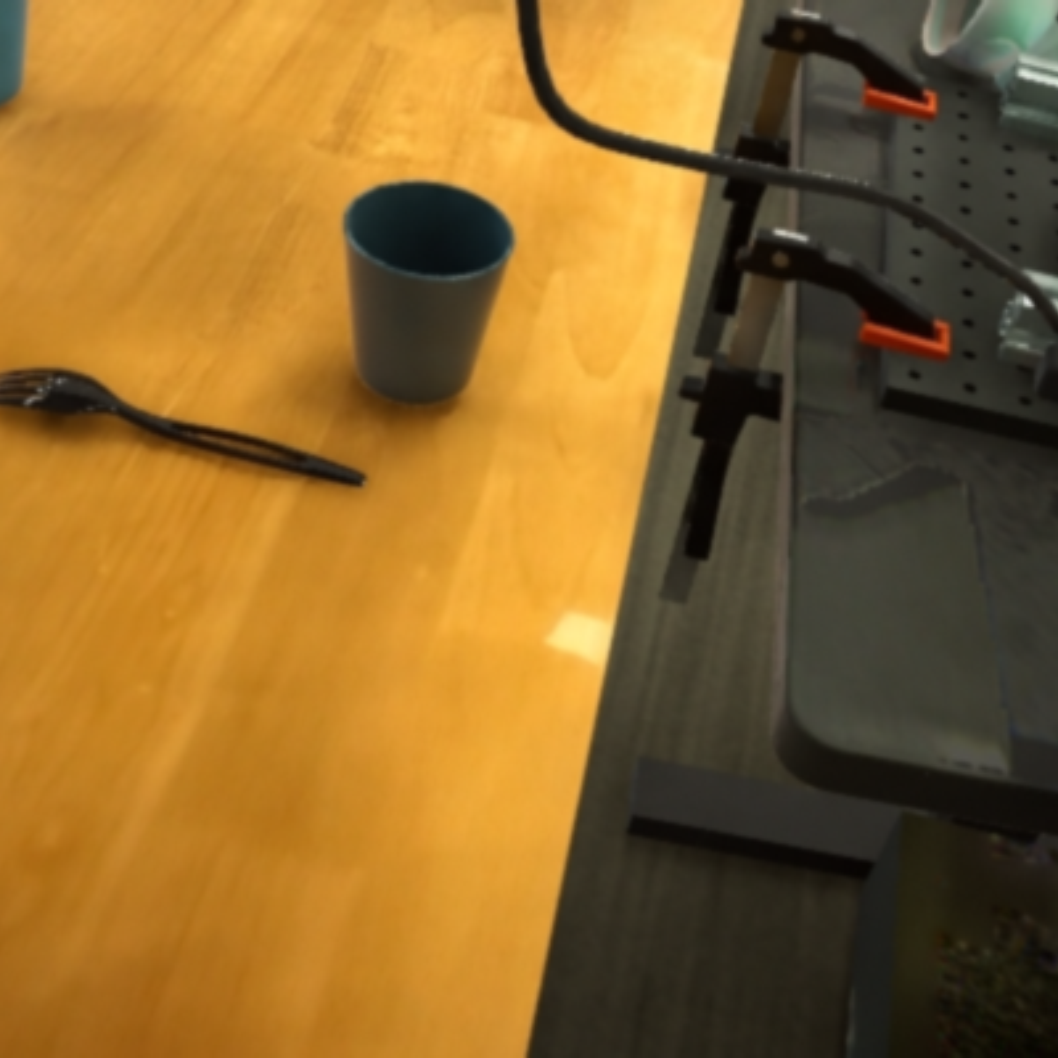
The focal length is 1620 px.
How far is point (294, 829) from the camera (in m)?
0.583
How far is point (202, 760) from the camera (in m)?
0.598
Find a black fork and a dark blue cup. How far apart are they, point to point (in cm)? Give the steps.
Black fork: at (88, 392), depth ≈ 70.7 cm
Dark blue cup: at (453, 239), depth ≈ 76.1 cm
Offset across the image ≈ 17.3 cm
Depth offset = 76.1 − 70.7 = 5.4 cm
Distance = √(offset across the image² + depth offset²) = √(17.3² + 5.4²) = 18.1 cm
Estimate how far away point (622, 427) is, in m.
0.775
